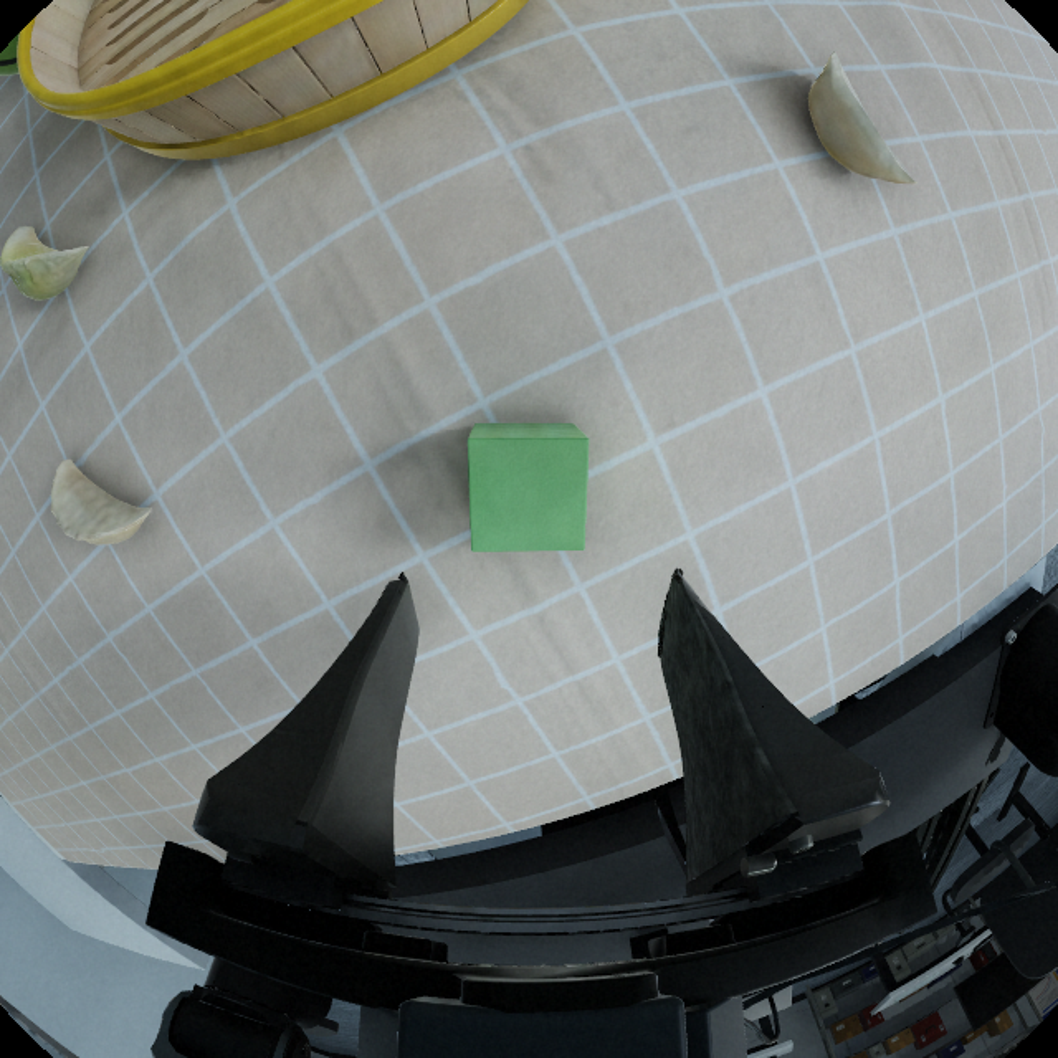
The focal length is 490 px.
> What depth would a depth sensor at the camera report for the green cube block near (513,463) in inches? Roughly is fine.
5
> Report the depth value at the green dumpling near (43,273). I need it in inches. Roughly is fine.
4
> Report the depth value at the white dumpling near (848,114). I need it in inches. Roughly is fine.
4
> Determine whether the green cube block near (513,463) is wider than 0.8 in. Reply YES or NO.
YES
